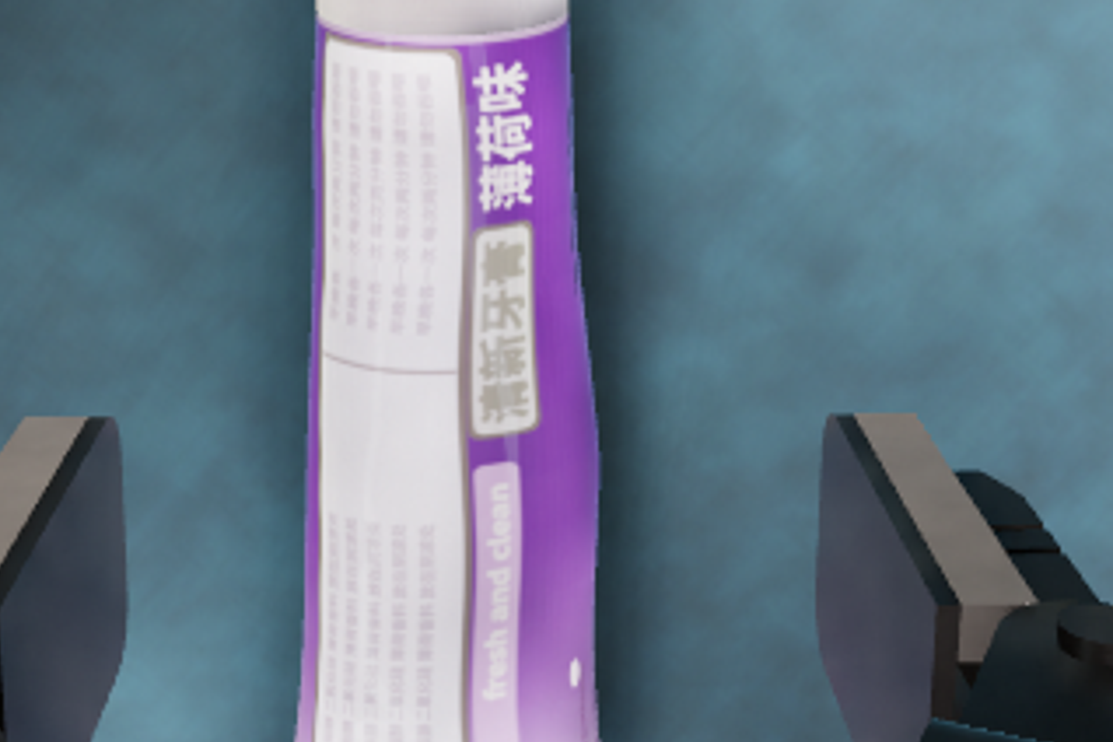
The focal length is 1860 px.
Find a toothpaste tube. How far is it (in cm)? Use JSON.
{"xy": [488, 666], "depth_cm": 26.2}
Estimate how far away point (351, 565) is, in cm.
25.6
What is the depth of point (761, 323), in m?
0.277
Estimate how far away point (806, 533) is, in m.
0.285
